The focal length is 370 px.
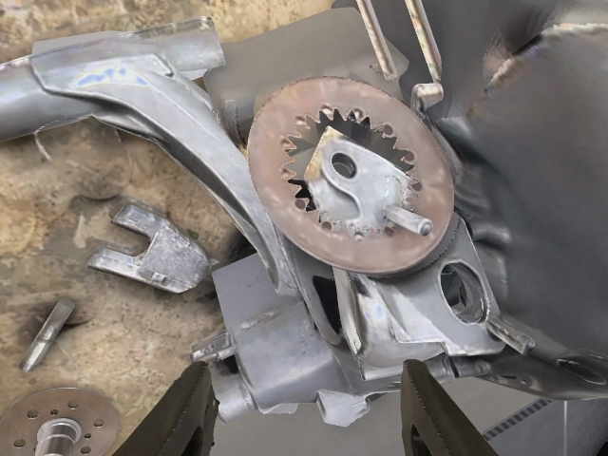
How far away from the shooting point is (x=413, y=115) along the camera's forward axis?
0.190 m

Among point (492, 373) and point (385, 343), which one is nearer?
point (385, 343)

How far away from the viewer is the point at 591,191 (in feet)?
0.496

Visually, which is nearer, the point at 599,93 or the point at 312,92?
the point at 599,93

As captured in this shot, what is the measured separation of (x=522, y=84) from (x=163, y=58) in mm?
214

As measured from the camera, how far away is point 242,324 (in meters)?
0.308

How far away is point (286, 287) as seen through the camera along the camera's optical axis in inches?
12.44

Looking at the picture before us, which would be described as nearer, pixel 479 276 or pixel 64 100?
pixel 479 276

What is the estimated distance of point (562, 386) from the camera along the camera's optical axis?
216 millimetres

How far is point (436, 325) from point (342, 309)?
0.076 metres

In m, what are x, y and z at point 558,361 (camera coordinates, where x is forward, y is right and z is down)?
(0.205, 0.139, 0.073)

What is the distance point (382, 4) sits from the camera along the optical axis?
26.6cm

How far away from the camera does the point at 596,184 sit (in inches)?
5.87

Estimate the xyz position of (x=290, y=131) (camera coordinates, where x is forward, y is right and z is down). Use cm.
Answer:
(19.4, -0.7, -5.0)

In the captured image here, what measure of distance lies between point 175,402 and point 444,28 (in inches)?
8.18

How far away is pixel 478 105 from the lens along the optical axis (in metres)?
0.167

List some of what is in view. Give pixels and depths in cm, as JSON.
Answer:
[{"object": "silver forked bracket", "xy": [183, 267], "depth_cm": 36.1}, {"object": "rusty toothed disc", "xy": [273, 160], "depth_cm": 19.4}, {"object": "steel shaft", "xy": [51, 322], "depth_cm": 33.7}]

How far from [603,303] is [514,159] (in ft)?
0.248
